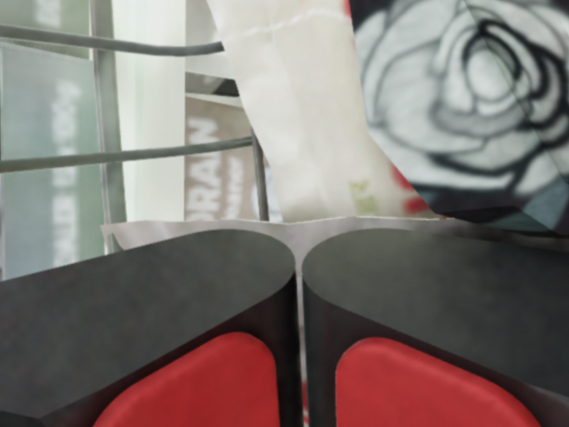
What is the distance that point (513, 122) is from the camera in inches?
4.00

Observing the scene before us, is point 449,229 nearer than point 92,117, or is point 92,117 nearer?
point 449,229

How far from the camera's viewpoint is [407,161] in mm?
109

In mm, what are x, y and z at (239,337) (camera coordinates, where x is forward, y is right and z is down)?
(86, -6, 17)

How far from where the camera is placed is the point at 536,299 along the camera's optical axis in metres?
0.086

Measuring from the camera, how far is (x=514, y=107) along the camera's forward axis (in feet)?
0.336

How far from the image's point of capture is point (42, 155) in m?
0.205

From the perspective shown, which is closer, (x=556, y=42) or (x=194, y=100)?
(x=556, y=42)

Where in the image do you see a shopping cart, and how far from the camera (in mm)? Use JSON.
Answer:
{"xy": [109, 160], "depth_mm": 146}

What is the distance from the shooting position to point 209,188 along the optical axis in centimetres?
38.7

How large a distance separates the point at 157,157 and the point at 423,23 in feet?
0.249

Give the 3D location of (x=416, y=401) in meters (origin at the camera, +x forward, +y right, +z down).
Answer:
(0.081, 0.017, 0.024)

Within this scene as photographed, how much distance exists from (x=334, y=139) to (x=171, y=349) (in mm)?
72

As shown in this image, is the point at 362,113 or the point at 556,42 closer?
the point at 556,42

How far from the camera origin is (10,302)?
0.093 metres

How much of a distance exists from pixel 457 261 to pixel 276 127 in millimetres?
67

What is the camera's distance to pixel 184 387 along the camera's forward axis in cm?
8.0

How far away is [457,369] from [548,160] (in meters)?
0.039
